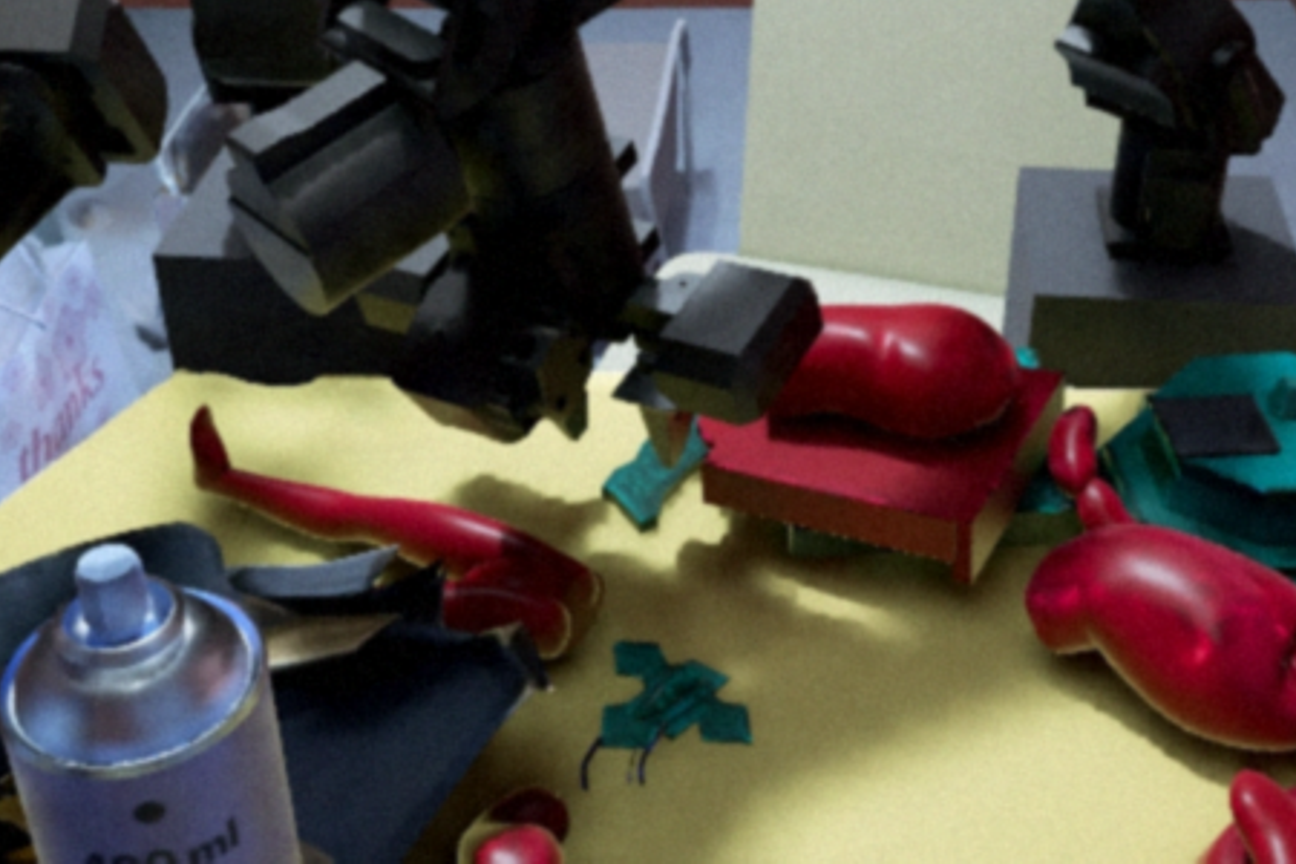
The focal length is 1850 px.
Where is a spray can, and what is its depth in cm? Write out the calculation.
Position in the image: (145, 744)
Edge pixels: (0, 736), (270, 693)
Size in the image = sqrt((270 - 0)**2 + (736 - 693)**2) = 273 px
True size ~ 6.6 cm
Depth = focal length * true size / size in the image = 1850 * 6.6 / 273 = 44.7 cm
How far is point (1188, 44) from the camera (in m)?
0.87
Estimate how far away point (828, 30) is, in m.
1.50
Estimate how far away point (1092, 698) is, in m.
0.69
